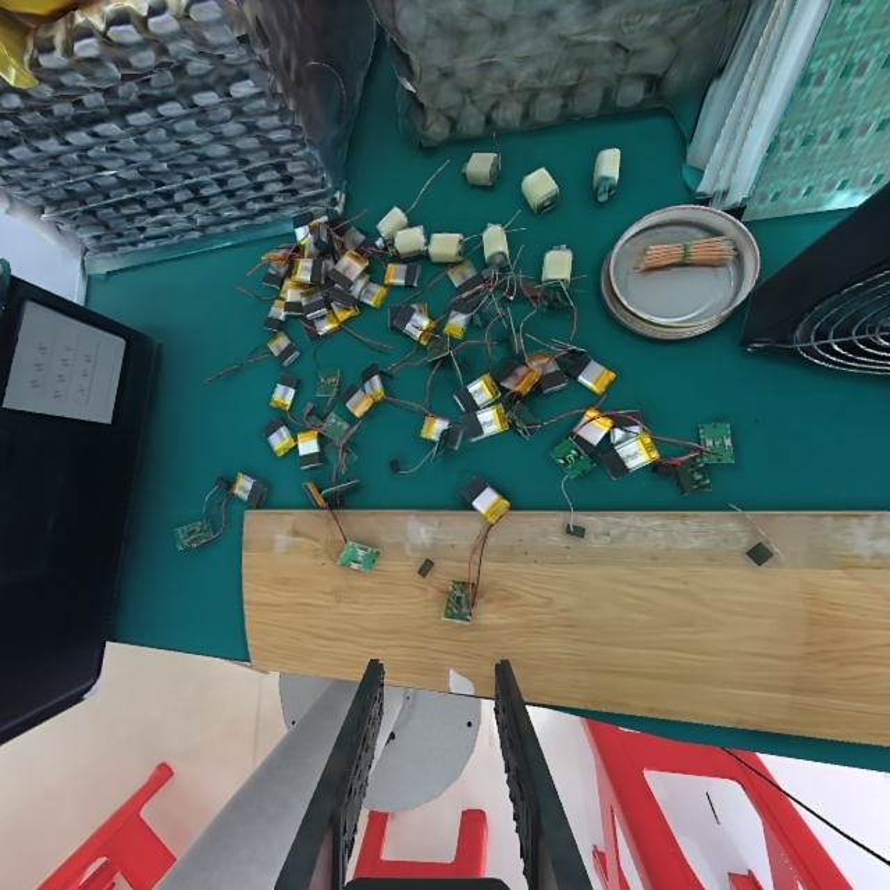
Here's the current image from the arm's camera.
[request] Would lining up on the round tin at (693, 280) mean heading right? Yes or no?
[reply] yes
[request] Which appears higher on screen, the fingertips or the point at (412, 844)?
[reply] the fingertips
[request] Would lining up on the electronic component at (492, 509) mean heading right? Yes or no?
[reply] yes
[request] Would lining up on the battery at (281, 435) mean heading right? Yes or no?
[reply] no
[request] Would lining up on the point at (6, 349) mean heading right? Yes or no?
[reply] no
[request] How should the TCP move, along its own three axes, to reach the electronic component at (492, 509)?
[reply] 3.6 cm to the right, 6.1 cm up and 7.6 cm forward
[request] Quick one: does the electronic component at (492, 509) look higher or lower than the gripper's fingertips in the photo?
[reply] higher
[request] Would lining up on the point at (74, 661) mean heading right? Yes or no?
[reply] no
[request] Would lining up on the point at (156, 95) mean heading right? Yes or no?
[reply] no
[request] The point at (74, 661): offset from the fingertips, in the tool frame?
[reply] 29.8 cm to the left, 6.9 cm down and 10.9 cm forward
